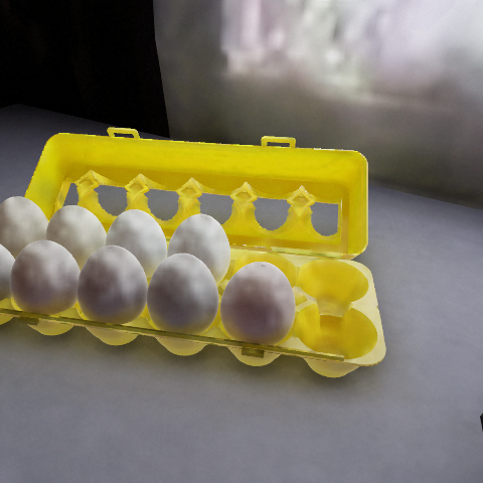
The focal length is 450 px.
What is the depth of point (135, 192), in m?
0.363
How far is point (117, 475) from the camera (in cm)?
20.9
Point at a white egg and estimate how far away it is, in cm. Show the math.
Pixel: (105, 279)
Endpoints: (107, 322), (118, 246)
Size in pixels = sqrt((118 - 107)^2 + (322 - 246)^2) = 77 px
Physical size: about 4.4 cm
Distance from the camera = focal length * physical size / size in pixels = 450 * 4.4 / 77 = 25.7 cm
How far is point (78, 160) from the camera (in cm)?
41.3
